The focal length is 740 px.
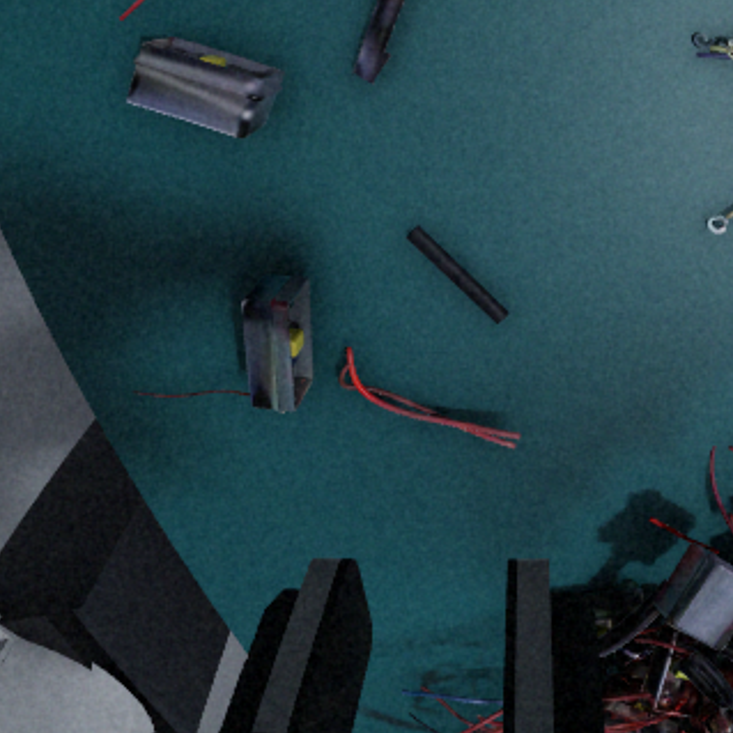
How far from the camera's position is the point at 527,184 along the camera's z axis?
0.255 m

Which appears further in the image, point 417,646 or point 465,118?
point 417,646

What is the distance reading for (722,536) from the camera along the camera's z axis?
0.311 m

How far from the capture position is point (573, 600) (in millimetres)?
106

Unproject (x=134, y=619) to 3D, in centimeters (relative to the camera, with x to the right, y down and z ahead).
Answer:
(-16.1, 15.9, 46.1)

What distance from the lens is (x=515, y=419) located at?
11.90 inches

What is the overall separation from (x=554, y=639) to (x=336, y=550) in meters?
0.264

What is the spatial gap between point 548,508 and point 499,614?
0.247ft

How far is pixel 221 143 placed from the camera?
26.8cm

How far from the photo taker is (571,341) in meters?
0.281

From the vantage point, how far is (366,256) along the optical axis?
0.919 ft

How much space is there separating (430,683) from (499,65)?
0.327 metres

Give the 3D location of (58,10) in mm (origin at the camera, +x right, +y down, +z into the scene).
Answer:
(-124, -139, 252)

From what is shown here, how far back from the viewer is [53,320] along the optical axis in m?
0.319

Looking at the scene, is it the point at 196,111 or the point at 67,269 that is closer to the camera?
the point at 196,111

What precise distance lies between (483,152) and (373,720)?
1.123ft
